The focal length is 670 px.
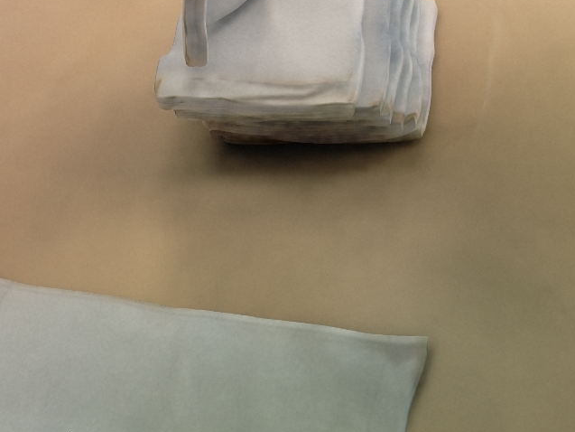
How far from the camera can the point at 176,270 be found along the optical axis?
1.498 ft

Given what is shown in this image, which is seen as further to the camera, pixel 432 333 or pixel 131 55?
pixel 131 55

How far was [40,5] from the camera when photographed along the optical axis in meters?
0.729

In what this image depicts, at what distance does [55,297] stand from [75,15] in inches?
14.62

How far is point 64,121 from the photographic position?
0.585 meters

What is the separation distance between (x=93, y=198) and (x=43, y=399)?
0.166 metres

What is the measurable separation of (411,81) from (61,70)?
13.52 inches

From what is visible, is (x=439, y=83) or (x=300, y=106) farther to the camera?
(x=439, y=83)

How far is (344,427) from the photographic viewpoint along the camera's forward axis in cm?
36.9

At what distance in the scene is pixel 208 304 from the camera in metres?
0.435

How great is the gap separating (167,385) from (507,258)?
0.219 meters

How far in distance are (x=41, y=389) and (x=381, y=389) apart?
0.677 ft

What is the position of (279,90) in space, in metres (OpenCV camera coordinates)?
(-0.006, -0.087, 0.461)

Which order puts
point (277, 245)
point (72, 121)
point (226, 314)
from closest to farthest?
point (226, 314) < point (277, 245) < point (72, 121)

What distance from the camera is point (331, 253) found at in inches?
17.49

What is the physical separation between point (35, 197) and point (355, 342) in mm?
288

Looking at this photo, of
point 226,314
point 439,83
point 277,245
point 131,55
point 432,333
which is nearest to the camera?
point 432,333

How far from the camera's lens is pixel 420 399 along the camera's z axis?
14.70 inches

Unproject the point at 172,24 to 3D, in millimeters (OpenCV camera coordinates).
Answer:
(-115, -191, 654)

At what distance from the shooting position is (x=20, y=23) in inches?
27.98

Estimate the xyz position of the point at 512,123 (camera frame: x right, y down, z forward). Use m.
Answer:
(0.162, -0.067, 0.491)

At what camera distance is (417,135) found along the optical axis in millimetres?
491

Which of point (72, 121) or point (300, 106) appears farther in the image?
point (72, 121)
